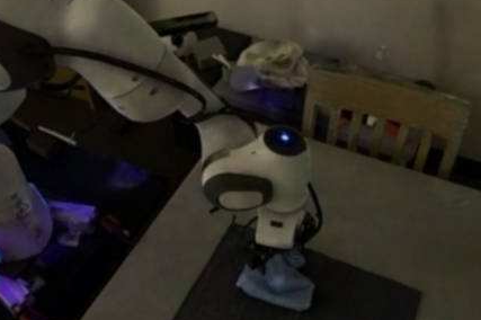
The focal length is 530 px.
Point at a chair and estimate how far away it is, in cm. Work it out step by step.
Location: (355, 87)
Edges: (305, 93), (461, 141)
Size in pixels = √((461 - 305)² + (141 - 93)²) = 163 px
True size ≈ 41.7 cm
Distance from the camera = focal length × true size / size in pixels = 530 × 41.7 / 163 = 135.6 cm
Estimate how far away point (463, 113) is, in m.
1.292
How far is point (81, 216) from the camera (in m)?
1.171
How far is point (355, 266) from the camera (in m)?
1.119
